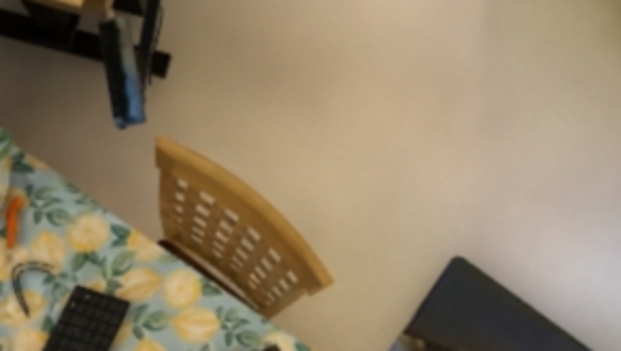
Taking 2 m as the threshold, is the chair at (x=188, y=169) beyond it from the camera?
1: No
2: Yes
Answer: 1: No
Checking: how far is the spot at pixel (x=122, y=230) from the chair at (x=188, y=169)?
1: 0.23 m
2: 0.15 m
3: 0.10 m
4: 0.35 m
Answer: 1: 0.23 m
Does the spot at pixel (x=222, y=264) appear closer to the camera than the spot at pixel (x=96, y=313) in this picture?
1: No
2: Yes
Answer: 1: No
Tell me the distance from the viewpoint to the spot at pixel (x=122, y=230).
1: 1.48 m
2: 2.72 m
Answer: 1: 1.48 m
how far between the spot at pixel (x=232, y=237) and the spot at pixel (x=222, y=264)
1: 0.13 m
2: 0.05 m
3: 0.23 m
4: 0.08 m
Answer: 3: 0.23 m
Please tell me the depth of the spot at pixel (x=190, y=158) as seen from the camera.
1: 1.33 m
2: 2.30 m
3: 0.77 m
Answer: 1: 1.33 m
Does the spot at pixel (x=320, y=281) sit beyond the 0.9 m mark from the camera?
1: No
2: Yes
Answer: 2: Yes
